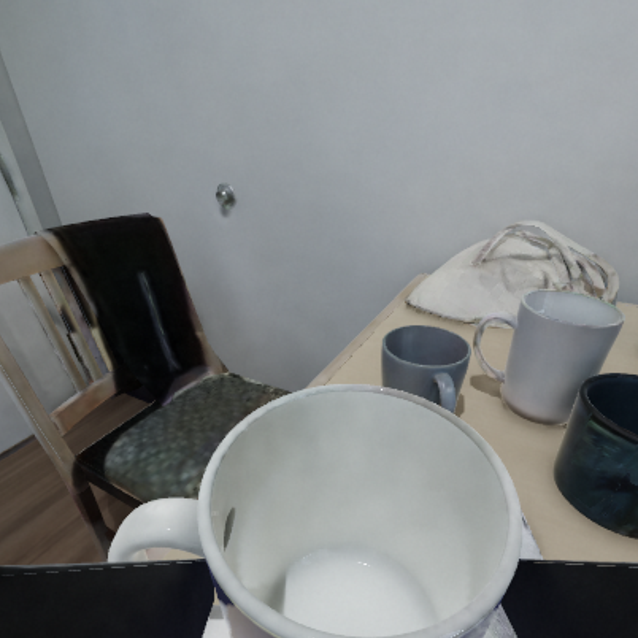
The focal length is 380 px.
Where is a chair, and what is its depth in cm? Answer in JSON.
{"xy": [180, 430], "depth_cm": 85.3}
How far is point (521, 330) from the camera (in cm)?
39.1
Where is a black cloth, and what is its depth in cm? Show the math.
Location: (142, 264)
Endpoints: (94, 220), (174, 394)
Size in the image = √((174 − 94)² + (394 − 220)²) = 192 px
Physical size ≈ 43.6 cm
Depth = focal length × physical size ÷ size in the image = 380 × 43.6 ÷ 192 = 86.3 cm
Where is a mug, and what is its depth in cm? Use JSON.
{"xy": [322, 567], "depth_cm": 16.6}
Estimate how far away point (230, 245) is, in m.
1.080
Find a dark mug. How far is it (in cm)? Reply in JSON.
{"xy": [618, 421], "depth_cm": 35.3}
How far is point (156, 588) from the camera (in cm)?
6.4
